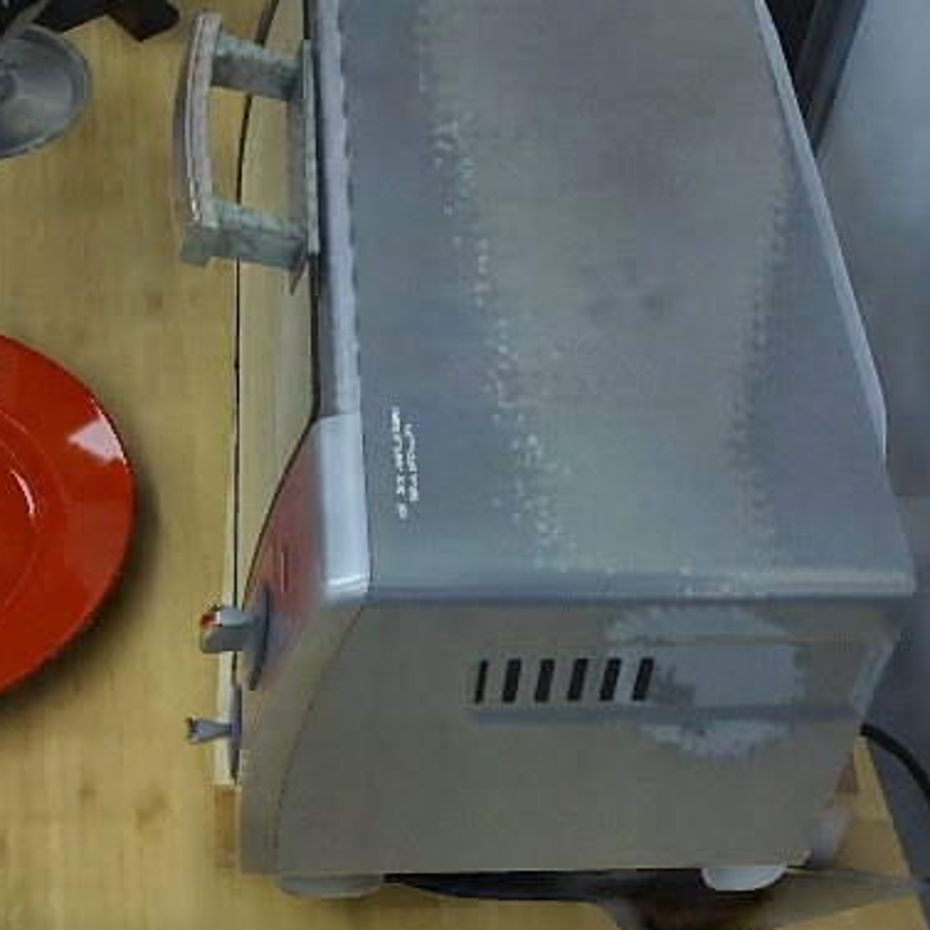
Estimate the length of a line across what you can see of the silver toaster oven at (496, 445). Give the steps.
Physical size ≈ 25.1 cm
Edges: (232, 451), (885, 437)
Apparent size = sqrt((885 - 232)^2 + (451 - 437)^2) = 653 px
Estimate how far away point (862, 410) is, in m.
0.674
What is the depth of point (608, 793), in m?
0.709
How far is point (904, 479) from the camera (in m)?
1.314
